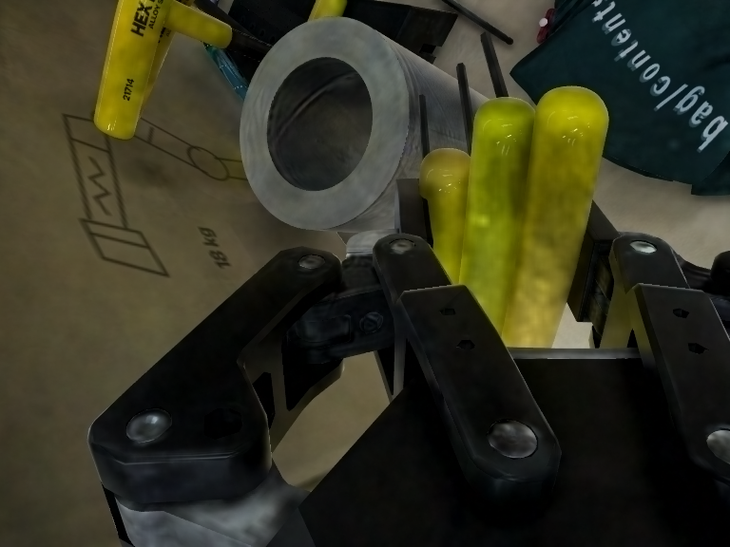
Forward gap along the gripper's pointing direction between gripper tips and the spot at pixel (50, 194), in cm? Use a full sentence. The approach-axis offset between the TCP and the spot at pixel (50, 194) is 10.2 cm.
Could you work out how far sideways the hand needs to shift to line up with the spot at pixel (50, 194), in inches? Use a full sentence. Taken left-right from the claw, the spot at pixel (50, 194) is located 7.0 in to the left.
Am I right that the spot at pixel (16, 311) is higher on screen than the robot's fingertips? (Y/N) N.
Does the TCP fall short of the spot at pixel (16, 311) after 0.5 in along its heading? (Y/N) Y
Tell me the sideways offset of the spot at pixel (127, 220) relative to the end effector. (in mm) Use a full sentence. The side-to-side move that centers the gripper on the spot at pixel (127, 220) is 152 mm to the left.
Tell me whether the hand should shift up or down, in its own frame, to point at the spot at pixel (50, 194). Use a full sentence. For pointing at the spot at pixel (50, 194), the required vertical shift in the tool frame is down.
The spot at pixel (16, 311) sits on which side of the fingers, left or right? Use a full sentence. To bring the tool in line with the spot at pixel (16, 311), nudge it left.
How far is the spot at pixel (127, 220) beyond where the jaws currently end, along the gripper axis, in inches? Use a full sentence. Measured along the approach axis, the fingertips are short of the spot at pixel (127, 220) by 4.7 in.
